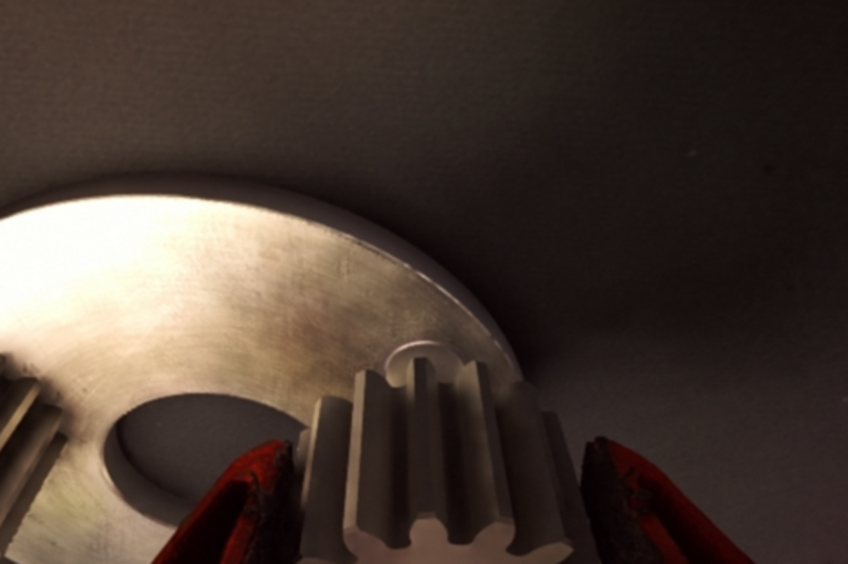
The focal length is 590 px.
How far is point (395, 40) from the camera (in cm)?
8.5
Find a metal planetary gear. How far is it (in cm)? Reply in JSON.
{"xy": [447, 514], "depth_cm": 6.9}
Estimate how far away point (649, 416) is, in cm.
13.2
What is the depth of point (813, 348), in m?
0.120
